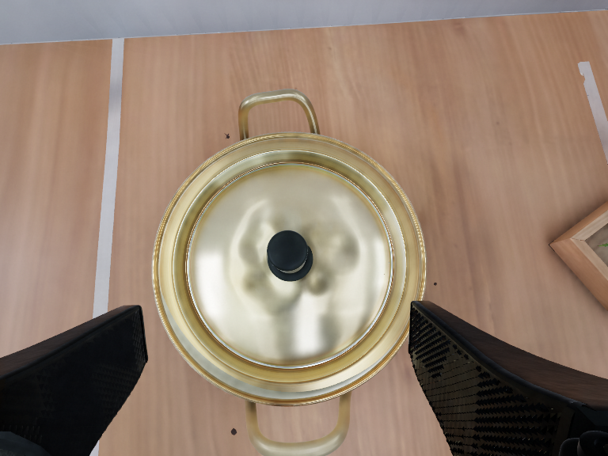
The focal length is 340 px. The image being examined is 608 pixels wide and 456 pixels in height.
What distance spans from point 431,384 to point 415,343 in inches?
0.56

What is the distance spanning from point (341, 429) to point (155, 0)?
360 mm

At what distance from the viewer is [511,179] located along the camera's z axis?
0.965ft

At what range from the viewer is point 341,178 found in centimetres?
22.7

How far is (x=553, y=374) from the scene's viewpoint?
6.2 centimetres

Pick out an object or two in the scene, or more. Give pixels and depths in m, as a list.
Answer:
- golden pot lid (325, 268): 0.204 m

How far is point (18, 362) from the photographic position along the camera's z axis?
0.074m

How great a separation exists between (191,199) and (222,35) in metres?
0.208

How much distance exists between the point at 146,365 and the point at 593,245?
36.5 cm

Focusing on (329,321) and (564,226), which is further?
(564,226)

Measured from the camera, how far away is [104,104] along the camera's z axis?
0.316 meters

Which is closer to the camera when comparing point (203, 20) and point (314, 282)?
point (314, 282)

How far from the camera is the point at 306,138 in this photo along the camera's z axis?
0.227 meters

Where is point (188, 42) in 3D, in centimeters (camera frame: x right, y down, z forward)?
(-11.4, -18.3, 33.2)

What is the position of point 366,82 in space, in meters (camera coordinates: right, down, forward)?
(0.060, -0.138, 0.319)

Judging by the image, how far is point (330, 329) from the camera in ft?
0.658

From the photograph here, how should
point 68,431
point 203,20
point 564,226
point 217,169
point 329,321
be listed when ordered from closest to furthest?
point 68,431
point 329,321
point 217,169
point 564,226
point 203,20

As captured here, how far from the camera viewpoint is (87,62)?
32.7cm
